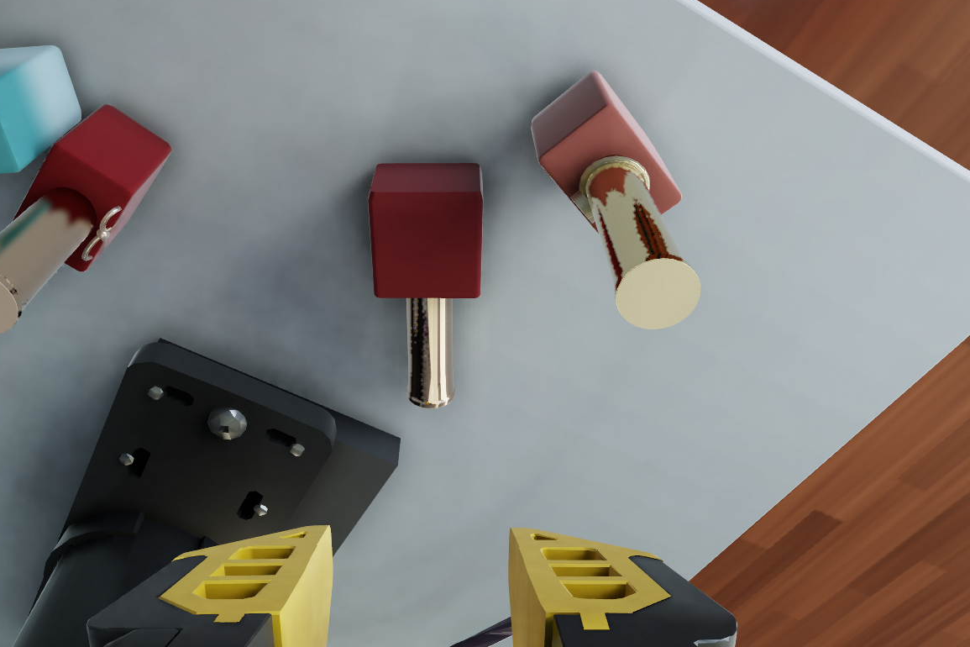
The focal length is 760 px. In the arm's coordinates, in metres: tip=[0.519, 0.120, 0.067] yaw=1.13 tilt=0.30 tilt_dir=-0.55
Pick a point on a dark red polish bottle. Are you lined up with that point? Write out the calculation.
Dark red polish bottle: pixel (441, 238)
Going straight down, the gripper lands at: (431, 363)
Error right in the picture ≈ 0.003 m
Error up in the picture ≈ 0.045 m
Picture right, in the arm's axes = (cos(yaw), sin(yaw)) = (cos(1.13), sin(1.13)) = (0.427, 0.904)
Picture up, in the arm's axes = (-sin(yaw), cos(yaw)) = (-0.904, 0.427)
Move = error right × picture right + error up × picture up = 0.003 × (0.427, 0.904) + 0.045 × (-0.904, 0.427) = (-0.039, 0.022) m
New position = tip + move = (0.519, 0.120) + (-0.039, 0.022) = (0.480, 0.142) m
Length of the move = √((-0.039)² + 0.022²) = 0.045 m
Lined up (within 0.02 m)? 0.045 ≥ 0.02, so no
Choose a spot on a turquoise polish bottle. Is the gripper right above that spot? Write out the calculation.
Turquoise polish bottle: pixel (12, 86)
Going straight down, the gripper lands at: (431, 363)
Error right in the picture ≈ -0.097 m
Error up in the picture ≈ 0.087 m
Picture right, in the arm's axes = (cos(yaw), sin(yaw)) = (cos(1.13), sin(1.13)) = (0.427, 0.904)
Picture up, in the arm's axes = (-sin(yaw), cos(yaw)) = (-0.904, 0.427)
Move = error right × picture right + error up × picture up = -0.097 × (0.427, 0.904) + 0.087 × (-0.904, 0.427) = (-0.120, -0.051) m
New position = tip + move = (0.519, 0.120) + (-0.120, -0.051) = (0.399, 0.069) m
Length of the move = √((-0.120)² + (-0.051)²) = 0.130 m
Lined up (within 0.02 m)? 0.130 ≥ 0.02, so no
